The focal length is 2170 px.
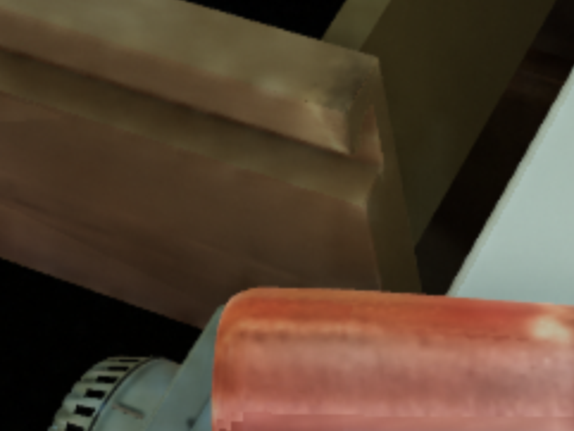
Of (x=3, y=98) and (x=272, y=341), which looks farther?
(x=3, y=98)

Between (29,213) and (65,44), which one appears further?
(29,213)

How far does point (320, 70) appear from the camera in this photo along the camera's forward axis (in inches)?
22.64

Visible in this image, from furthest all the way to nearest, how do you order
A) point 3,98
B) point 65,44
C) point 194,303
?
point 194,303 > point 3,98 > point 65,44

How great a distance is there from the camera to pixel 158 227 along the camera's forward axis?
0.665 metres

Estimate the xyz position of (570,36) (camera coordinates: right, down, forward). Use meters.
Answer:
(0.124, -0.078, 0.945)

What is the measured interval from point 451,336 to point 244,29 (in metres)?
0.252

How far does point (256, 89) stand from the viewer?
1.893 ft

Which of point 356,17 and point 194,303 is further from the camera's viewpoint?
point 194,303

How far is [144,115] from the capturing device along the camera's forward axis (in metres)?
0.629

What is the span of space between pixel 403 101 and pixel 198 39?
8.6 centimetres

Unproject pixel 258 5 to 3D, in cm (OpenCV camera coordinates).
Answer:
(-0.9, -6.7, 69.3)

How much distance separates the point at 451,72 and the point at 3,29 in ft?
0.481

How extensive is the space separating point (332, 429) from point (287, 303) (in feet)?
0.076

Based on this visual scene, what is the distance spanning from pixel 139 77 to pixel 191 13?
0.023 meters

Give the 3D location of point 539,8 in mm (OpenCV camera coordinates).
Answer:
(86, -71, 738)

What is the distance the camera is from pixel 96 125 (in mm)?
633

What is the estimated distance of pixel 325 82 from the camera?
572 mm

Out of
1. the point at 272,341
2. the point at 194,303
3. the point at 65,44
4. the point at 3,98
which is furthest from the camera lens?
the point at 194,303

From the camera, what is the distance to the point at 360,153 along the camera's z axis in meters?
0.601

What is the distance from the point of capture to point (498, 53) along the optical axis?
0.715 m

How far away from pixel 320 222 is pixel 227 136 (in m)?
0.036

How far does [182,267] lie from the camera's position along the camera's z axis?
0.679 meters
